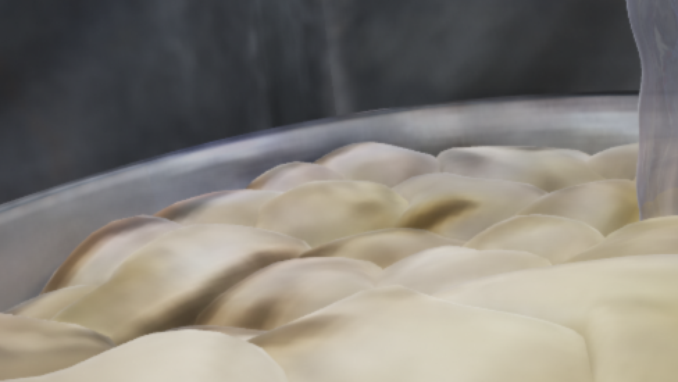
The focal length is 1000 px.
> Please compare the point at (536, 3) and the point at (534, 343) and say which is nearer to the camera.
the point at (534, 343)
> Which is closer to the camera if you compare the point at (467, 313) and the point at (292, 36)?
It looks like the point at (467, 313) is nearer.
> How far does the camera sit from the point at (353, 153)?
The camera is 34.6 centimetres from the point at (353, 153).
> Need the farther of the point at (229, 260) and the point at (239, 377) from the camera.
The point at (229, 260) is the farther one.
